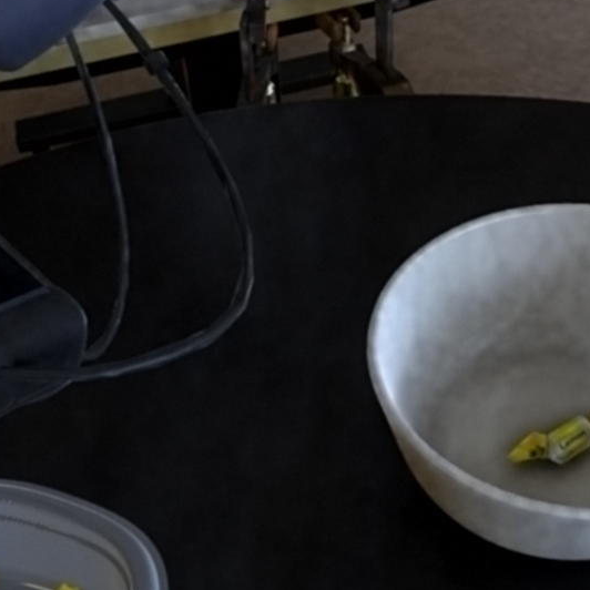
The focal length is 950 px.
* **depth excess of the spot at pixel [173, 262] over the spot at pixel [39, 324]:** 31.6 centimetres
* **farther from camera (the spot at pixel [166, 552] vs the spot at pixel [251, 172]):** the spot at pixel [251, 172]
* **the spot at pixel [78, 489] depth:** 44.6 centimetres
